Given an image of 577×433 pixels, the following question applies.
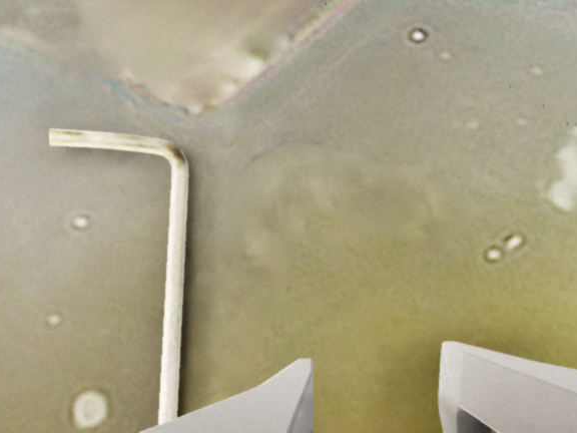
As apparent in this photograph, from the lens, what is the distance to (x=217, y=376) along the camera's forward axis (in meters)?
0.155

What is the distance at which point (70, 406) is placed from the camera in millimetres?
153

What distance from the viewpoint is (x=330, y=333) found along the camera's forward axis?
0.157 m

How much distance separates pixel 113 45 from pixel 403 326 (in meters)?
0.109

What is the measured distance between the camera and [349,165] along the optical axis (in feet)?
0.551

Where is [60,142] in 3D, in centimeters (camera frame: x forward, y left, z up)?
(16.1, 5.7, 1.9)

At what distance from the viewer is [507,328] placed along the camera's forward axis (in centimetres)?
15.7

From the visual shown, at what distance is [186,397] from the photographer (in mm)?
153

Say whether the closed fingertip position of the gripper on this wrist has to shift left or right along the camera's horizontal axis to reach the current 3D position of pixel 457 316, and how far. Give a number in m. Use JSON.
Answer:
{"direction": "right", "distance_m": 0.025}

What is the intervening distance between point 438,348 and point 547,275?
0.034m

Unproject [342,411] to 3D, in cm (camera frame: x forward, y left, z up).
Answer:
(15.2, -1.3, -4.7)

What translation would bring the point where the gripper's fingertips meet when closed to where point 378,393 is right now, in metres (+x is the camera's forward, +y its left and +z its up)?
(0.031, -0.005, -0.011)

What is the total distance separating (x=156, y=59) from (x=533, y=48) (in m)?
0.106

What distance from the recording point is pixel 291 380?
9.3cm

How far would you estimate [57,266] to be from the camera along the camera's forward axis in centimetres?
16.2

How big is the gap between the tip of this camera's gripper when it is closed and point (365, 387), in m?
0.032

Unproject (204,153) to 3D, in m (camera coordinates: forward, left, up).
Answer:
(0.169, 0.022, 0.017)

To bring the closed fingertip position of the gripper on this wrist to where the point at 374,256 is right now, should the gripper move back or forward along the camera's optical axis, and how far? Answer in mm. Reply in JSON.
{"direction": "forward", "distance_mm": 39}

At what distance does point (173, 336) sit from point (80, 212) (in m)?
0.041

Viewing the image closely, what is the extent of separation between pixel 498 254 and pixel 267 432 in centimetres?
11.5

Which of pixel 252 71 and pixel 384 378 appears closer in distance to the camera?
pixel 384 378

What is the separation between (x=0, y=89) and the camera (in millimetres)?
174

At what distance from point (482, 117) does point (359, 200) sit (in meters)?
0.042
